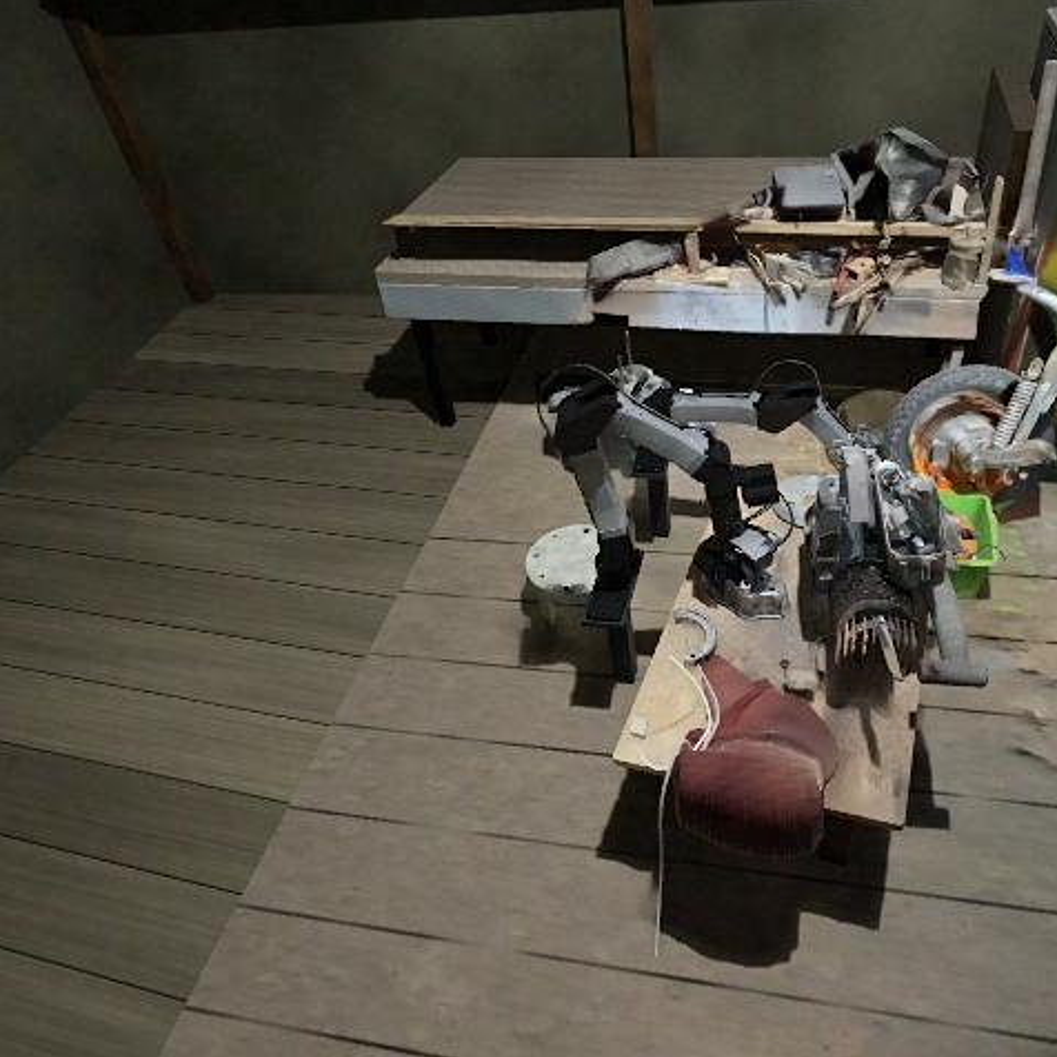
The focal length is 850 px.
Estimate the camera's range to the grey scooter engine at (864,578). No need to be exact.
Around 1.3 metres.
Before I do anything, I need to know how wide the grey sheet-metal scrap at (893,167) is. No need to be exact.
Around 0.2 metres.
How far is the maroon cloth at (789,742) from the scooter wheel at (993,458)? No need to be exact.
Around 0.9 metres.
